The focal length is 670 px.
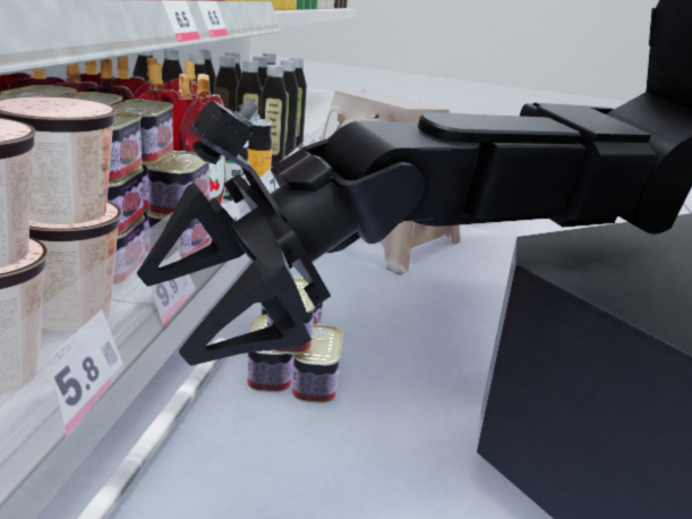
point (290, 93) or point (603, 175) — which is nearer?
point (603, 175)

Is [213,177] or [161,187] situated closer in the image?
[161,187]

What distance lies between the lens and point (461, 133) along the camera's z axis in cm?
48.7

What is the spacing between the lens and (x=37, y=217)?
24.35 inches

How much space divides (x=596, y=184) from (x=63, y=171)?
18.04 inches

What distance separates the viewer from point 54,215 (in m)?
0.617

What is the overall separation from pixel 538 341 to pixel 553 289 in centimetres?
5.2

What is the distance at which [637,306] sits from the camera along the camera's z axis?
0.532 meters

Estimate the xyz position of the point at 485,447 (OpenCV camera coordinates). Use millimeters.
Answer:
(141, 190, 659)

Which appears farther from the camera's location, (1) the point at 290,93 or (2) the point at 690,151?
(1) the point at 290,93

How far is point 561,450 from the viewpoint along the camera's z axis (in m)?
0.572

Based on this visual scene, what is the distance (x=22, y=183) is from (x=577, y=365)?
18.09 inches

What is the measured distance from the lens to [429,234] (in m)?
1.291

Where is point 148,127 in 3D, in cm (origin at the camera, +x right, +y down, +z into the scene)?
(-22.7, -15.1, 79.8)

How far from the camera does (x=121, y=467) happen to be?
0.637 m

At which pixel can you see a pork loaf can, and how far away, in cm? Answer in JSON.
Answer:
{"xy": [322, 368], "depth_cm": 78.3}

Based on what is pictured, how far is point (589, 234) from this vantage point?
0.705 metres

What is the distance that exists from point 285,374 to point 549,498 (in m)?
0.349
